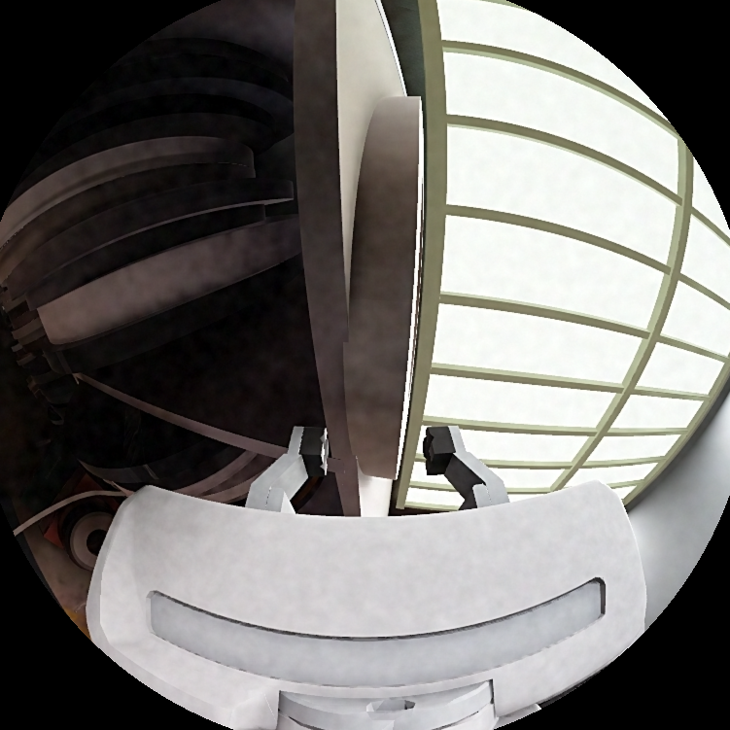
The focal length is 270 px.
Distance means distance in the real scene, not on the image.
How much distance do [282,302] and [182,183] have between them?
0.256 meters

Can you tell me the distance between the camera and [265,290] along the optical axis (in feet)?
0.746

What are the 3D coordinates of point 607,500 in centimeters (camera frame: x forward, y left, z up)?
(6.5, -9.5, -5.3)

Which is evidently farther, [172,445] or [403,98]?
[172,445]

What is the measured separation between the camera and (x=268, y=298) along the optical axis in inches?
15.98

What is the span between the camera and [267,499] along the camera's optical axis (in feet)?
0.275

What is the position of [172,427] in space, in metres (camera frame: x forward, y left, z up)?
(0.205, 0.182, -0.060)

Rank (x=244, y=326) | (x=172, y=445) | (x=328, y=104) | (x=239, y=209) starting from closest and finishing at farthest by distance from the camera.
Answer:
(x=328, y=104) → (x=172, y=445) → (x=239, y=209) → (x=244, y=326)

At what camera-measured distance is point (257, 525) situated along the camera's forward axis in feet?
0.223

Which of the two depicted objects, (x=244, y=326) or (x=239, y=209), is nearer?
(x=239, y=209)

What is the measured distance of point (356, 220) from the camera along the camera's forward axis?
98 millimetres

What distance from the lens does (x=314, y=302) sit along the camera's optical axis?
0.347 ft

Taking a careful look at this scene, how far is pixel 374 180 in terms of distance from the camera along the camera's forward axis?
95mm

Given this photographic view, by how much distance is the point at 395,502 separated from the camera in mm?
1199

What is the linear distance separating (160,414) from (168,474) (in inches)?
2.32

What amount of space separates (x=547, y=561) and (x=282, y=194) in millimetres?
310

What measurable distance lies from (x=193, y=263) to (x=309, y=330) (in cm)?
16.4
